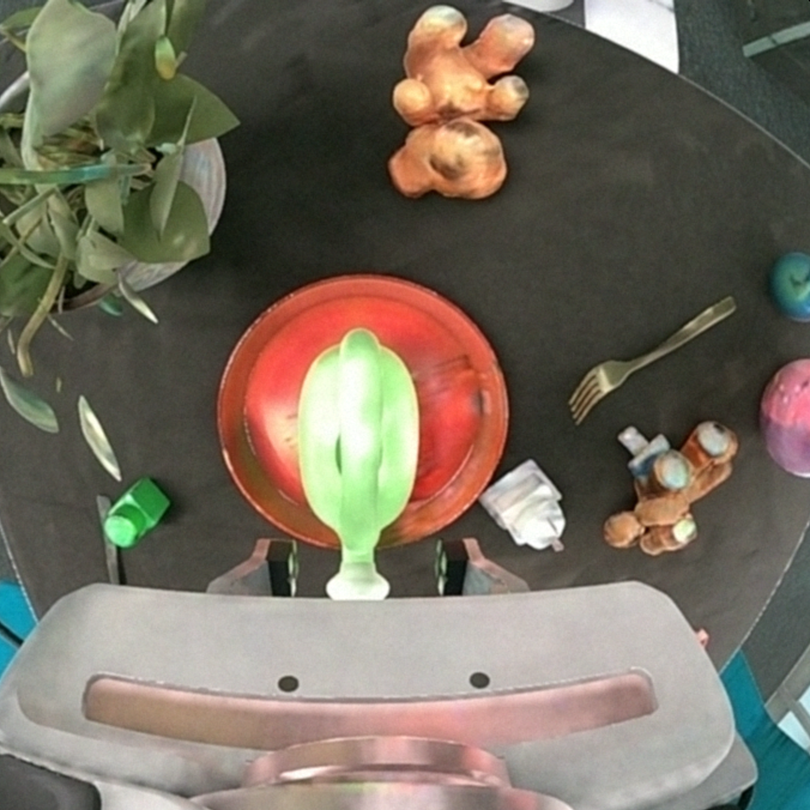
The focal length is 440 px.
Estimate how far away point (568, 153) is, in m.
0.238
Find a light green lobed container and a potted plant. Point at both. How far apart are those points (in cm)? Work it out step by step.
Light green lobed container: at (350, 384), depth ≈ 18.5 cm
Potted plant: at (127, 147), depth ≈ 10.6 cm
Gap in the image plane ≈ 10.1 cm
Depth gap = 18.5 - 10.6 = 7.9 cm
Distance = √(gap in the image plane² + depth gap²) = √(10.1² + 7.9²) = 12.8 cm
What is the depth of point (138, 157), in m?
0.133
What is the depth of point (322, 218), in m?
0.261
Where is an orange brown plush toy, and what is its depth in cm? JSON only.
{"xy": [460, 161], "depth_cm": 20.7}
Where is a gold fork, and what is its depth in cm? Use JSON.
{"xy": [611, 379], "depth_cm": 30.2}
